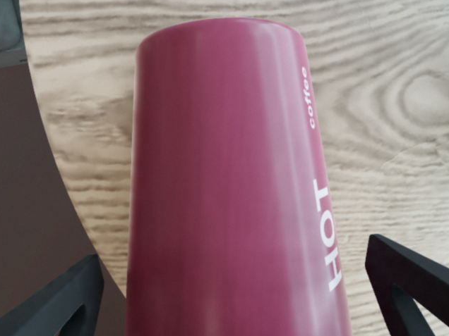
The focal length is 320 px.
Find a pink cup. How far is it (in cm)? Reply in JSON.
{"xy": [268, 253], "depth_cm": 8.5}
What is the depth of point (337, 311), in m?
0.094
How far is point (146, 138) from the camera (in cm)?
9.8
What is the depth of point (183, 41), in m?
0.093
